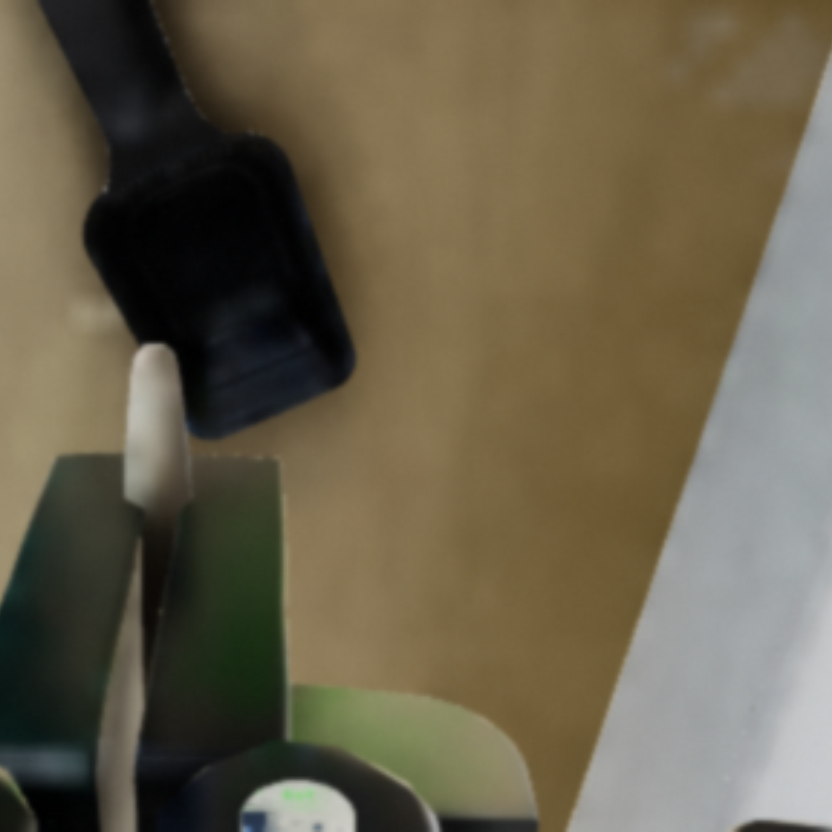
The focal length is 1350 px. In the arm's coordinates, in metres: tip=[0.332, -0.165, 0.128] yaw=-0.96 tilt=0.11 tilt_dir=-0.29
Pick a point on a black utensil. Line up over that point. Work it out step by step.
Black utensil: at (232, 330)
Going straight down, the gripper lands at: (154, 185)
Error right in the picture ≈ 0.016 m
Error up in the picture ≈ -0.032 m
Picture right, in the arm's axes = (cos(yaw), sin(yaw)) = (cos(-0.96), sin(-0.96)) = (0.574, -0.819)
Picture up, in the arm's axes = (-sin(yaw), cos(yaw)) = (0.819, 0.574)
Move = error right × picture right + error up × picture up = 0.016 × (0.574, -0.819) + (-0.032) × (0.819, 0.574) = (-0.017, -0.031) m
Target = tip + move = (0.332, -0.165) + (-0.017, -0.031) = (0.315, -0.196) m
Distance to move = √((-0.017)² + (-0.031)²) = 0.035 m
Lined up already (within 0.02 m)? 0.035 ≥ 0.02, so no
